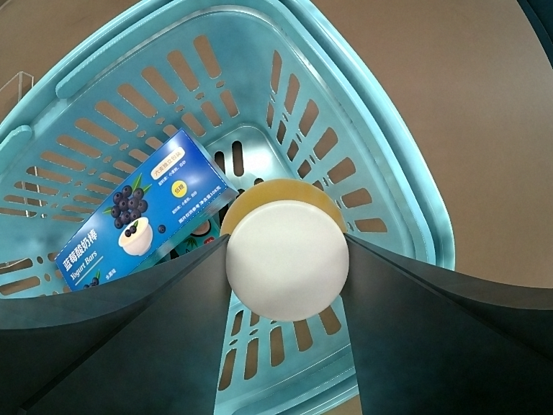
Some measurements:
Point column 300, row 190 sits 12.4 centimeters from the camera.
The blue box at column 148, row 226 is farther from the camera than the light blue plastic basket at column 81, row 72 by 8.0 centimeters.
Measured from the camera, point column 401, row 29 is 29.7 centimeters away.
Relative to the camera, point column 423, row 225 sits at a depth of 11.4 centimeters.
